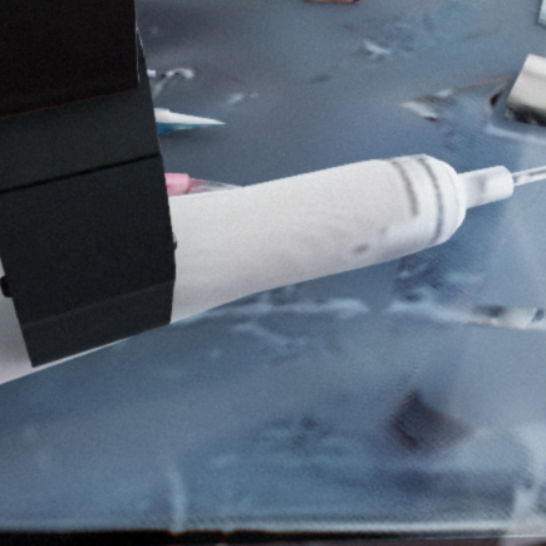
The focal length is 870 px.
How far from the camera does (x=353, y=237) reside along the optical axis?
20.8 cm

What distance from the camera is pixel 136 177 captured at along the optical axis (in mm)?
139

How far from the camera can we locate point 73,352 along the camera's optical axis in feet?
0.567

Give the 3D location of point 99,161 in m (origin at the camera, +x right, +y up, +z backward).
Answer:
(-0.026, 0.017, -0.135)

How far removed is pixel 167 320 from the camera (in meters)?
0.177

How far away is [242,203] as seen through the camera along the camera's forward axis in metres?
0.201

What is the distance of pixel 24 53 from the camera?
0.117 meters

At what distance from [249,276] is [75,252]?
0.063 meters

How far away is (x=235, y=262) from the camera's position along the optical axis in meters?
0.197

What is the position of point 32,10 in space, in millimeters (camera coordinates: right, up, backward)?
(-30, 33, -111)

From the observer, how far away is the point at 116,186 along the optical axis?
139 mm

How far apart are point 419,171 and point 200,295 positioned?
0.213ft

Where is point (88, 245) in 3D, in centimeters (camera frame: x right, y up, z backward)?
(-2.9, 0.5, -14.4)

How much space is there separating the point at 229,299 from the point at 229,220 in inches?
0.76

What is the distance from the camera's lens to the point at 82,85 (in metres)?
0.125
